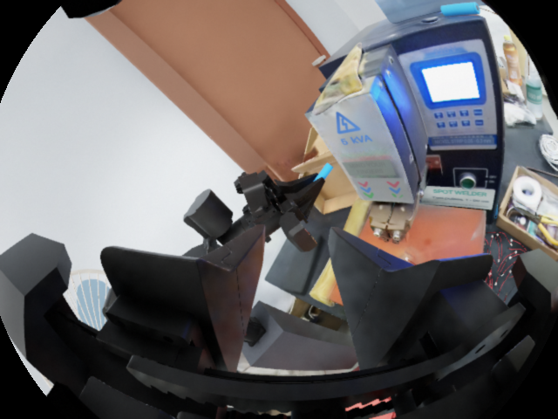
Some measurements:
Given the black spot welder at (404, 133) and the small brown tool carton at (510, 230), the farther one from the lens is the small brown tool carton.
From the viewpoint of this photo, pixel (221, 187) is 74 centimeters away.
Measured from the camera, pixel (301, 281) is 51 centimeters away.
Seen from the camera, pixel (436, 98) lies further off than pixel (246, 315) by about 10 centimeters.
The camera depth at pixel (396, 312) is 5 centimeters.
The camera's distance to pixel (381, 195) comes out to 21 centimeters.
